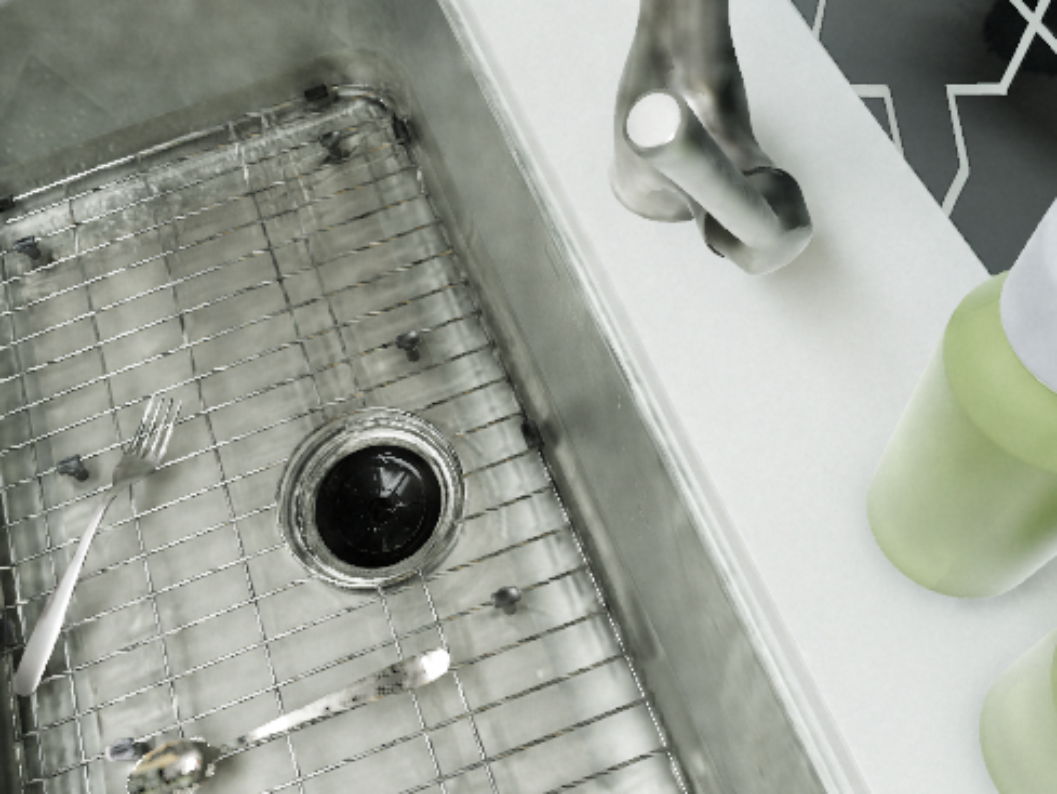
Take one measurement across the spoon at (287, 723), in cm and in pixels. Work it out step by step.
Physical span ≈ 19.2 cm
Opposite edges: (127, 788), (449, 659)
Span in the image = √((449 − 127)² + (788 − 659)²) = 347 px
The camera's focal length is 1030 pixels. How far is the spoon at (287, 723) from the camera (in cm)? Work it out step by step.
Distance = focal length × physical span ÷ span in the image = 1030 × 19.2 ÷ 347 = 57.0 cm
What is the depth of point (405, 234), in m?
0.729
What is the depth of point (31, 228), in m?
0.802
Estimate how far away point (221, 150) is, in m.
0.812
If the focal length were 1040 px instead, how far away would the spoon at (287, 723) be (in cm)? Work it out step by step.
Distance = focal length × physical span ÷ span in the image = 1040 × 19.2 ÷ 347 = 57.5 cm
